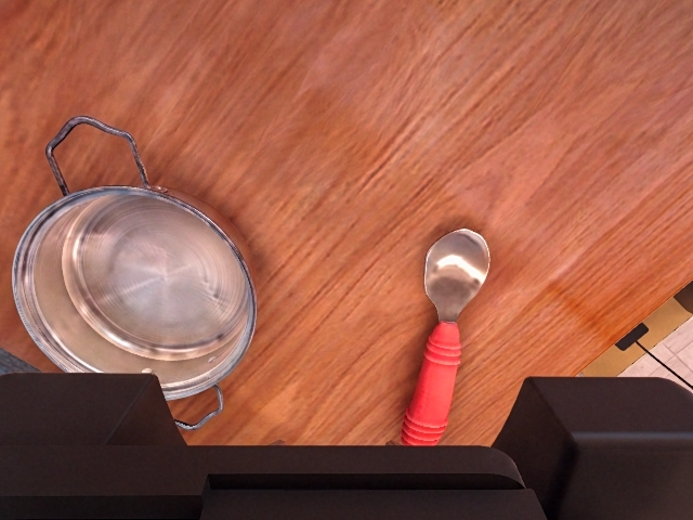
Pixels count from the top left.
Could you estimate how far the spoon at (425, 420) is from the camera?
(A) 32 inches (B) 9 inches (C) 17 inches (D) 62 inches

B

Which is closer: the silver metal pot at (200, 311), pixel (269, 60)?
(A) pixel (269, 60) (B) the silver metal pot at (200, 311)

A

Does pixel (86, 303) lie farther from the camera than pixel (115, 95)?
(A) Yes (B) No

A

